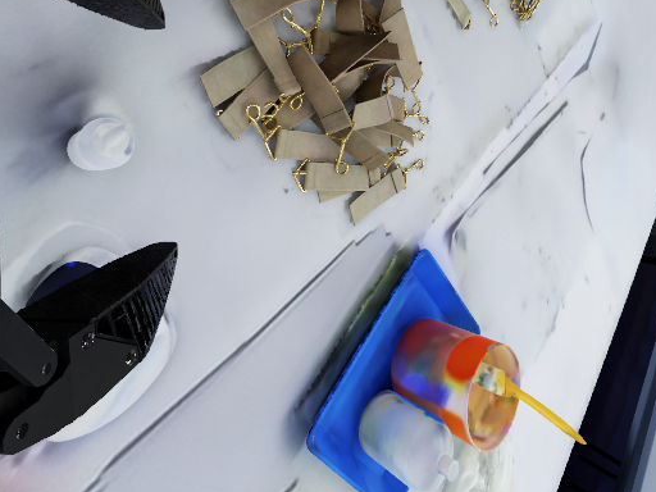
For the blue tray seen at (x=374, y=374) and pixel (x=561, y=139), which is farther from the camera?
pixel (x=561, y=139)
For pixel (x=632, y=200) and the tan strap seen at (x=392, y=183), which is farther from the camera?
pixel (x=632, y=200)
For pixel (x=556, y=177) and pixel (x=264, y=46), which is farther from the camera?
pixel (x=556, y=177)
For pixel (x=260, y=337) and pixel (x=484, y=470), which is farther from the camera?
pixel (x=484, y=470)
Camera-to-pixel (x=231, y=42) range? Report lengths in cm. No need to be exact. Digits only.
39
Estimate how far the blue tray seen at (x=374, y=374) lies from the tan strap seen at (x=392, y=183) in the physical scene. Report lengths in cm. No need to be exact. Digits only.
26
